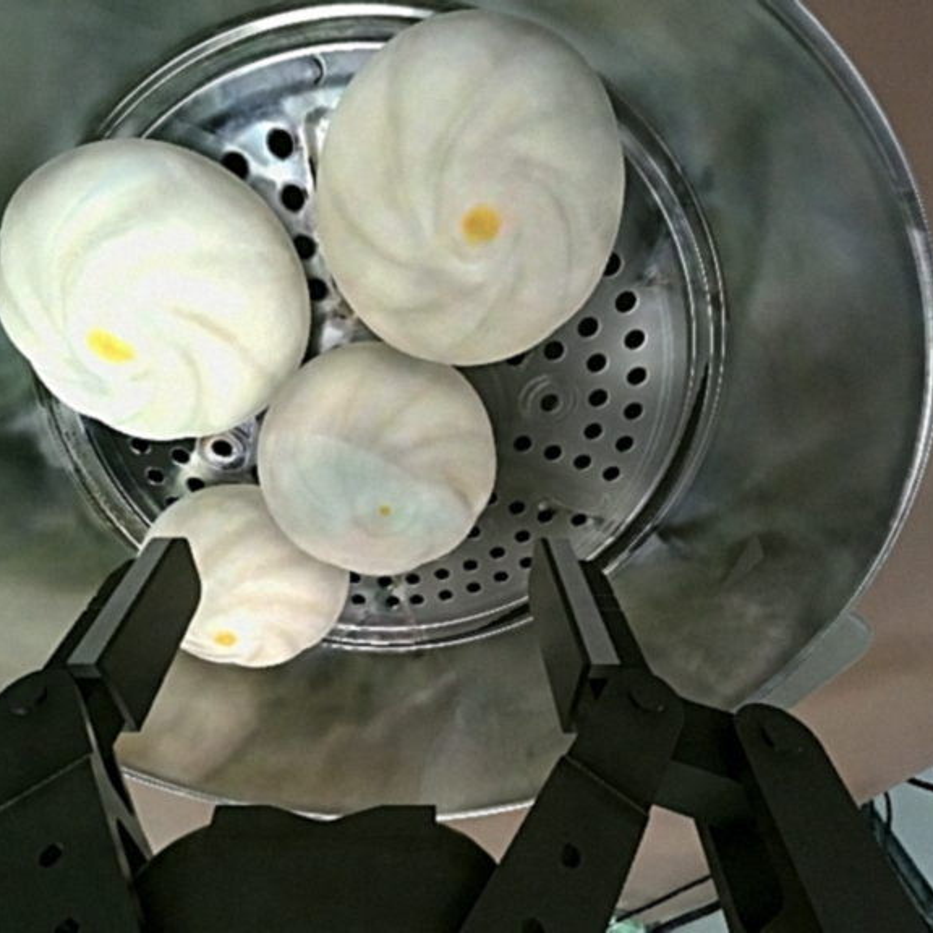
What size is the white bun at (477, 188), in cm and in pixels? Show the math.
True size: about 7.1 cm
Edge pixels: (321, 150), (618, 224)
Size in pixels = sqrt((618 - 321)^2 + (224 - 150)^2) = 306 px
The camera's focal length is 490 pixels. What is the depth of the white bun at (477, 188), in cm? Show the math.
Depth = focal length * true size / size in pixels = 490 * 7.1 / 306 = 11.4 cm
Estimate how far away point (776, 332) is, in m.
0.134
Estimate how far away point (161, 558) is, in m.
0.111
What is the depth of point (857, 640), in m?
0.149
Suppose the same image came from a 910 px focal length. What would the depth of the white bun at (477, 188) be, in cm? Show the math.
Depth = focal length * true size / size in pixels = 910 * 7.1 / 306 = 21.1 cm
